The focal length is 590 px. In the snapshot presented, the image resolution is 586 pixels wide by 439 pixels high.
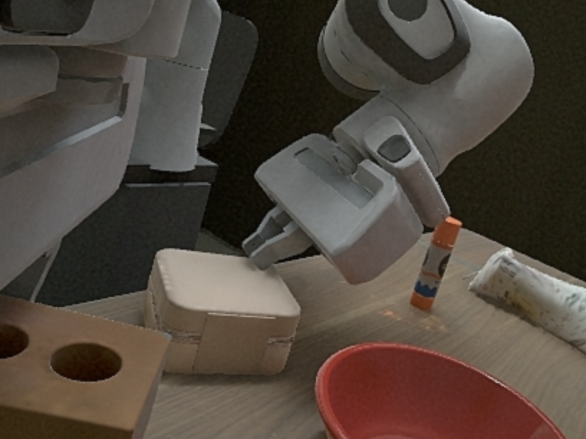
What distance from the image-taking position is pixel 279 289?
0.460 meters

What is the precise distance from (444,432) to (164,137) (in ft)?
1.770

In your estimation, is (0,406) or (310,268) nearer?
(0,406)

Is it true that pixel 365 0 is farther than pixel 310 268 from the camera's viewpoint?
No

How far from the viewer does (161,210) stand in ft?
2.705

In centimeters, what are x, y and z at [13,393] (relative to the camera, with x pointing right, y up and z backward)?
(-7.5, -4.7, -17.4)

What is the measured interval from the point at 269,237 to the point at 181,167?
1.154 ft

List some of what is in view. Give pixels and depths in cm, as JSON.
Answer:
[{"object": "orange glue stick", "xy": [427, 276], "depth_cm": 62.3}, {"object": "beige jewelry box", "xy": [239, 319], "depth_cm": 41.1}, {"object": "patterned pouch", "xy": [514, 281], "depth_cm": 68.9}]

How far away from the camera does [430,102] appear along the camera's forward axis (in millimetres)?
463

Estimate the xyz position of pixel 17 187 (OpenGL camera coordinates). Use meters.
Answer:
(-0.070, 0.009, -0.160)

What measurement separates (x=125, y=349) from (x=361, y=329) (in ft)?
1.209

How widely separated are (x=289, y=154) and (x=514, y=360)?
304mm

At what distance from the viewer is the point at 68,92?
0.497ft

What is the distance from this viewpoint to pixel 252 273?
0.474 m

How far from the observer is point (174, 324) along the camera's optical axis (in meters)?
0.402

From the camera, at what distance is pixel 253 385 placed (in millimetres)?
423

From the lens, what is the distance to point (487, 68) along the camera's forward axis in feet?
1.517

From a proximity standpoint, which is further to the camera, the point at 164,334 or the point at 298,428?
the point at 298,428
